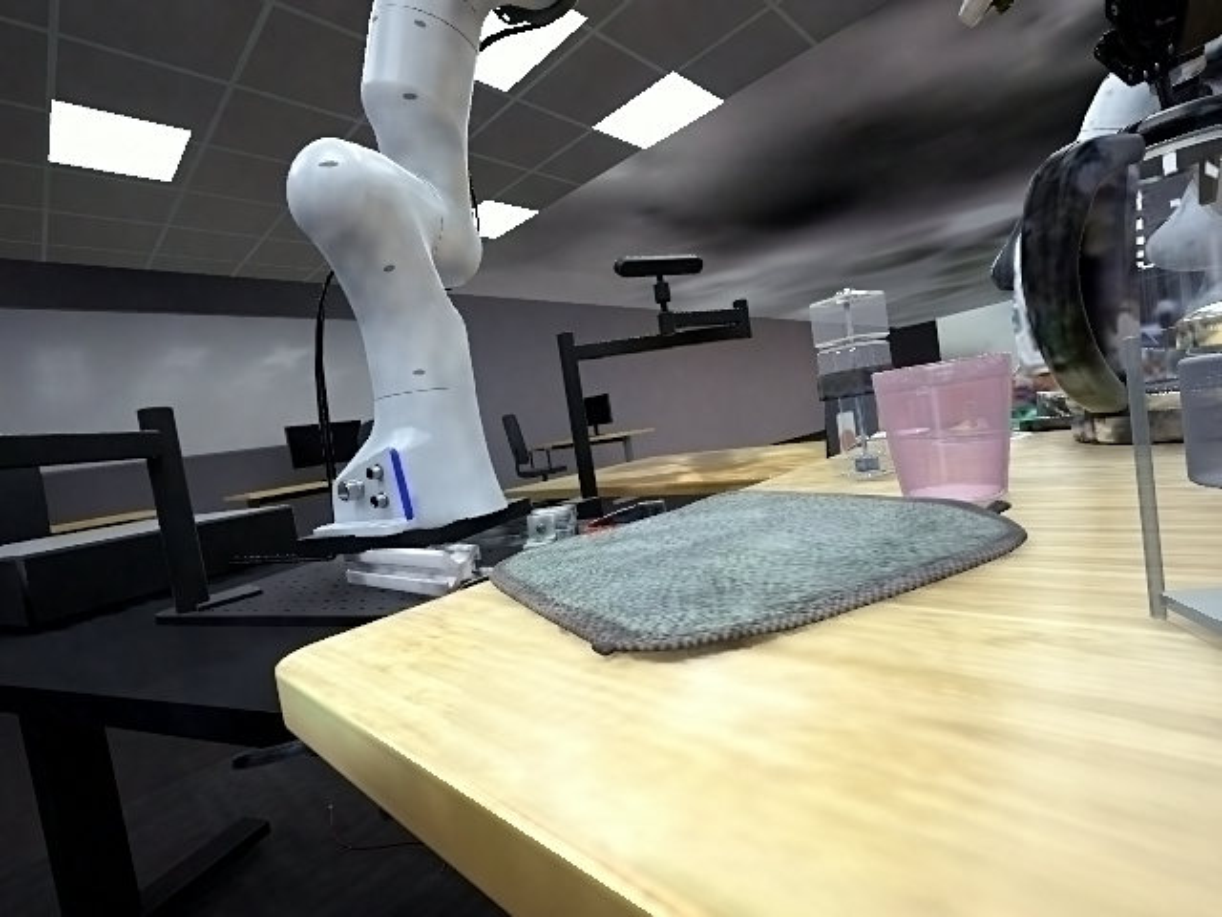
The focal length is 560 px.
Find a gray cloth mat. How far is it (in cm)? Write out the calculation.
Location: (732, 572)
Opposite edges: (523, 603), (1005, 516)
Span in the image = sqrt((1005 - 523)^2 + (603 - 516)^2) = 490 px
Actual span ≈ 23.1 cm
Depth = focal length * actual span / span in the image = 560 * 23.1 / 490 = 26.4 cm
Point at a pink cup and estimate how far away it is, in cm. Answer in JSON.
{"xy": [934, 434], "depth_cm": 31.9}
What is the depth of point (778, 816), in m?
0.102
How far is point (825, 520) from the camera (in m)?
0.315
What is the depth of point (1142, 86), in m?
1.006
